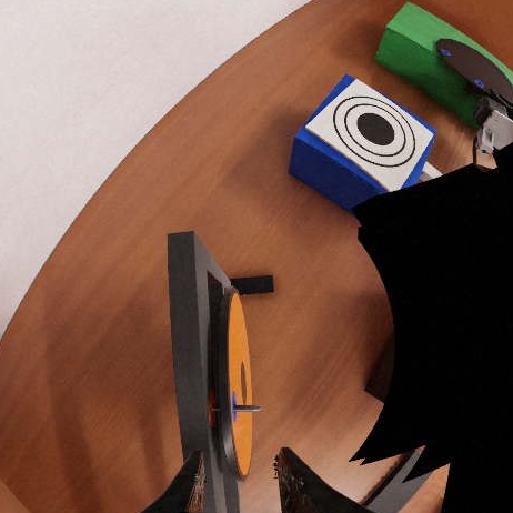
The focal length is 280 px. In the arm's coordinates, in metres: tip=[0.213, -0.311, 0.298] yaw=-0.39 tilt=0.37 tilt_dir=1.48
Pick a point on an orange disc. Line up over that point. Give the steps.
Orange disc: pixel (224, 343)
Where the gripper would land: (252, 365)
Gap right in the image: about -0.010 m
Gap up in the image: about 0.043 m
Image right, in the arm's axes = (cos(yaw), sin(yaw)) = (cos(-0.39), sin(-0.39)) = (0.925, -0.380)
Image up, in the arm's axes = (-sin(yaw), cos(yaw)) = (0.380, 0.925)
Move = gap right * image right + gap up * image up = -0.010 * (0.925, -0.380) + 0.043 * (0.380, 0.925) = (0.007, 0.044) m
Target = tip + move = (0.213, -0.311) + (0.007, 0.044) = (0.220, -0.267) m
Distance to move = sqrt(0.007^2 + 0.044^2) = 0.045 m
Already lined up (within 0.02 m)? 0.045 >= 0.02, so no
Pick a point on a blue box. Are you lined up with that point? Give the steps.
Blue box: pixel (308, 157)
Where the gripper would land: (252, 365)
Gap right in the image: about 0.069 m
Gap up in the image: about 0.230 m
Image right, in the arm's axes = (cos(yaw), sin(yaw)) = (cos(-0.39), sin(-0.39)) = (0.925, -0.380)
Image up, in the arm's axes = (-sin(yaw), cos(yaw)) = (0.380, 0.925)
Move = gap right * image right + gap up * image up = 0.069 * (0.925, -0.380) + 0.230 * (0.380, 0.925) = (0.151, 0.187) m
Target = tip + move = (0.213, -0.311) + (0.151, 0.187) = (0.364, -0.124) m
Distance to move = sqrt(0.151^2 + 0.187^2) = 0.240 m
Lined up (within 0.02 m)? 0.240 >= 0.02, so no
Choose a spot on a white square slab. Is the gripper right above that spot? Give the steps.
White square slab: pixel (362, 140)
Where the gripper would land: (252, 365)
Gap right in the image: about 0.128 m
Gap up in the image: about 0.238 m
Image right, in the arm's axes = (cos(yaw), sin(yaw)) = (cos(-0.39), sin(-0.39)) = (0.925, -0.380)
Image up, in the arm's axes = (-sin(yaw), cos(yaw)) = (0.380, 0.925)
Move = gap right * image right + gap up * image up = 0.128 * (0.925, -0.380) + 0.238 * (0.380, 0.925) = (0.209, 0.172) m
Target = tip + move = (0.213, -0.311) + (0.209, 0.172) = (0.422, -0.139) m
Distance to move = sqrt(0.209^2 + 0.172^2) = 0.271 m
Lined up (within 0.02 m)? 0.271 >= 0.02, so no
